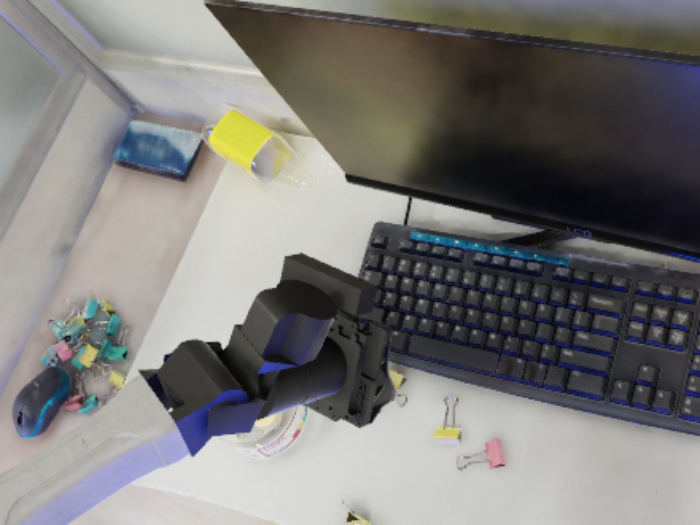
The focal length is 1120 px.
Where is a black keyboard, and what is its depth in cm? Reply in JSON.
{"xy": [583, 339], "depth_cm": 107.8}
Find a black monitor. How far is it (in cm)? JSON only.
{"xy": [433, 128], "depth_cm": 100.7}
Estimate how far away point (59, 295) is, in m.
1.518
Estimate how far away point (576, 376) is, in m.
1.068
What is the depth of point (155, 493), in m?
1.313
